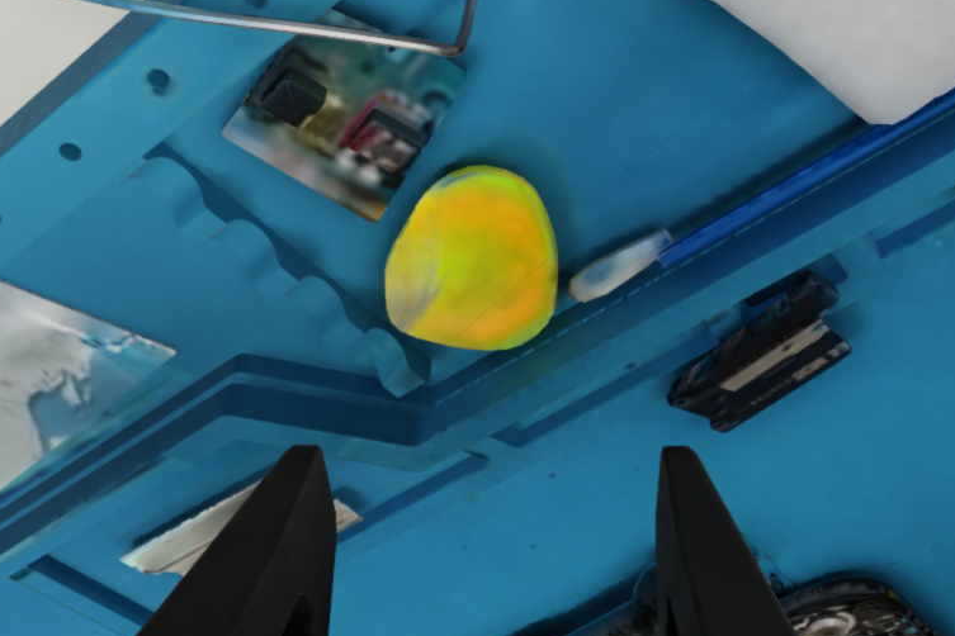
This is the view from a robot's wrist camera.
Q: Forward distance along the gripper's pointing direction, fingertips to the small black phone module at (794, 340)?
(a) 5.0 centimetres
(b) 14.1 centimetres
(c) 3.0 centimetres
(d) 8.4 centimetres
A: c
Q: How much left-right adjustment before the fingers are lined up with the small black phone module at (794, 340)?
(a) 3.8 centimetres left
(b) 3.8 centimetres right
A: b
Q: distance gripper fingertips→the yellow pry pick at (481, 238)?
(a) 10.7 centimetres
(b) 3.4 centimetres
(c) 6.0 centimetres
(d) 1.9 centimetres
A: b
Q: Gripper fingertips — closer to the surface at (237, 488) or the surface at (515, 139)?
(a) the surface at (515, 139)
(b) the surface at (237, 488)
A: a
